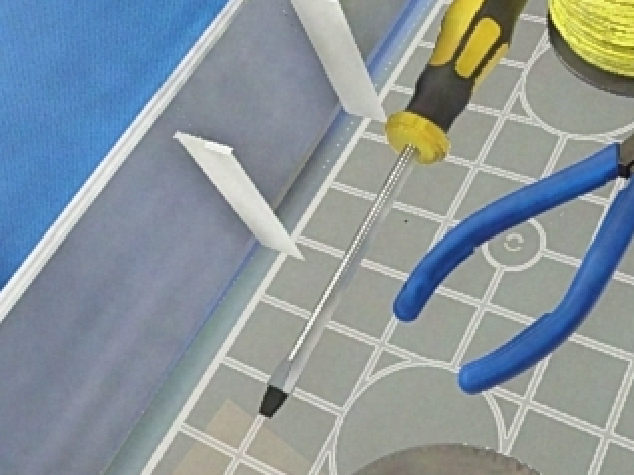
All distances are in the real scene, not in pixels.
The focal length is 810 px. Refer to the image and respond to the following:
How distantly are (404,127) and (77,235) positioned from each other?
106mm

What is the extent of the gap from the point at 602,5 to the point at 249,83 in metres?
0.114

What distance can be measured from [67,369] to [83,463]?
0.108 ft

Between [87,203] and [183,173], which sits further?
[183,173]

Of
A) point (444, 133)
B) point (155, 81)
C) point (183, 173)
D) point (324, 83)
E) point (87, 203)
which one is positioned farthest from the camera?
point (155, 81)

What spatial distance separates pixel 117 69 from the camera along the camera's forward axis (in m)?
0.368

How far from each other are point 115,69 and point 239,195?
146 mm

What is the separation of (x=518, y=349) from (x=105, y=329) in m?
0.115

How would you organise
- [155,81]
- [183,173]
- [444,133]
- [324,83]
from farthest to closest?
[155,81]
[324,83]
[444,133]
[183,173]

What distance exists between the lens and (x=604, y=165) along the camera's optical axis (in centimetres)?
24.4

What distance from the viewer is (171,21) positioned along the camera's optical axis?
374 millimetres

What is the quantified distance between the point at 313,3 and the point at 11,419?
145 mm

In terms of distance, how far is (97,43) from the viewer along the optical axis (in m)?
0.382

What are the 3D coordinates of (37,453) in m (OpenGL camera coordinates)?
(-0.073, -0.057, -0.230)

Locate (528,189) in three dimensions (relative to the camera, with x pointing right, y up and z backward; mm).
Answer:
(67, 15, -249)

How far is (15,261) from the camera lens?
1.070ft

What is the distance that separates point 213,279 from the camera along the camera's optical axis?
0.880 feet

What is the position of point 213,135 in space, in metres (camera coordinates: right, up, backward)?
(-0.031, 0.031, -0.249)

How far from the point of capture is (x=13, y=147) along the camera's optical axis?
14.23 inches

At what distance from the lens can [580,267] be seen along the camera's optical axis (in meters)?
0.231

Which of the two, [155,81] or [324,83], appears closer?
[324,83]

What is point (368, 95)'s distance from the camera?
28.3cm

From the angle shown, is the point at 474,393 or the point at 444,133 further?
the point at 444,133
